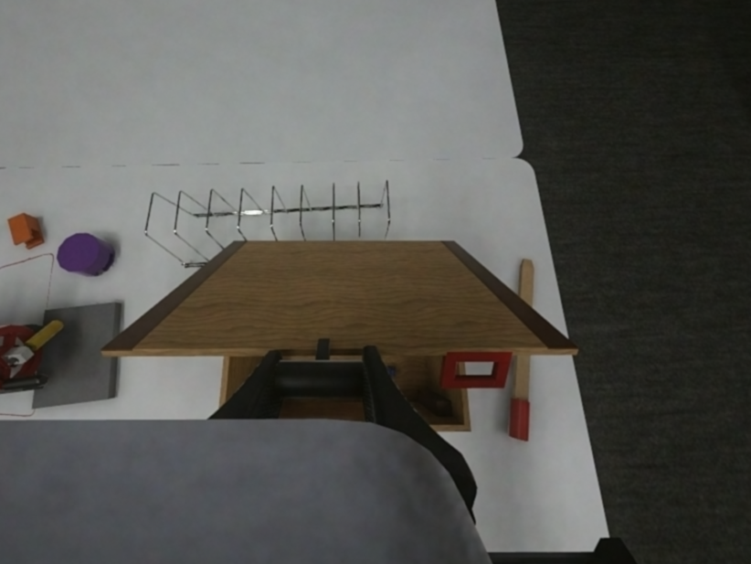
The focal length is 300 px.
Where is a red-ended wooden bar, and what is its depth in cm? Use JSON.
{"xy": [522, 429], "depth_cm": 38.7}
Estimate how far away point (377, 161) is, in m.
0.511
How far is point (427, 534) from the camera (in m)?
0.016
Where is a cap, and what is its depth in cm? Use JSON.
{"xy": [79, 261], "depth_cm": 42.9}
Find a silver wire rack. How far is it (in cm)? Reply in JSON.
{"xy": [224, 214], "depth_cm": 48.0}
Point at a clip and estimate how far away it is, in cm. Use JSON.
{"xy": [24, 232], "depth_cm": 45.0}
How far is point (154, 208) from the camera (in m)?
0.486
